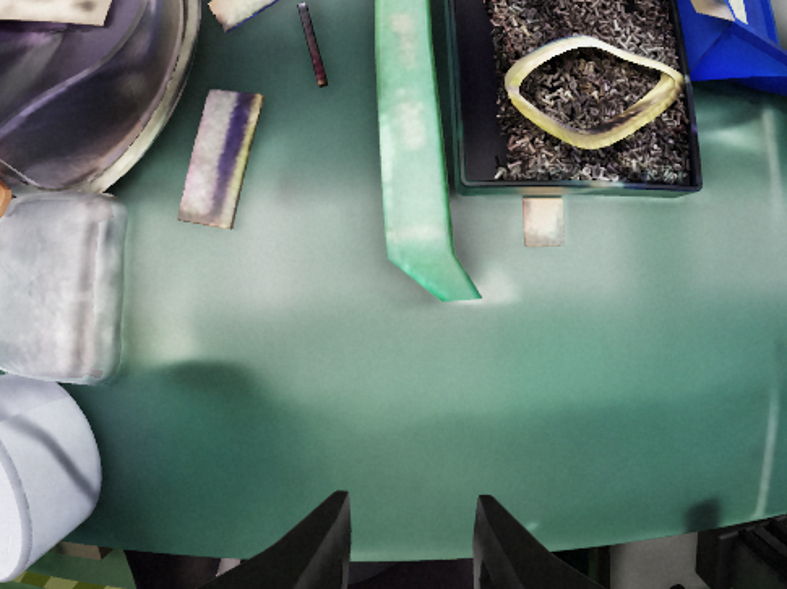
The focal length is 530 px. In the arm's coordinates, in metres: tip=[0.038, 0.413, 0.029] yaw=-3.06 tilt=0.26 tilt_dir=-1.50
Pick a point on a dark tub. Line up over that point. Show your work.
Dark tub: pixel (25, 30)
Going straight down, the gripper lands at: (415, 396)
Offset right in the image: about -0.195 m
Offset up in the image: about 0.172 m
Image right, in the arm's axes = (cos(yaw), sin(yaw)) = (cos(-3.06), sin(-3.06)) = (-0.997, -0.082)
Image up, in the arm's axes = (-sin(yaw), cos(yaw)) = (0.082, -0.997)
Move = offset right * image right + offset up * image up = -0.195 * (-0.997, -0.082) + 0.172 * (0.082, -0.997) = (0.209, -0.155) m
New position = tip + move = (0.038, 0.413) + (0.209, -0.155) = (0.247, 0.258) m
Length of the move = sqrt(0.209^2 + (-0.155)^2) = 0.260 m
Lined up already (within 0.02 m)? 0.260 >= 0.02, so no
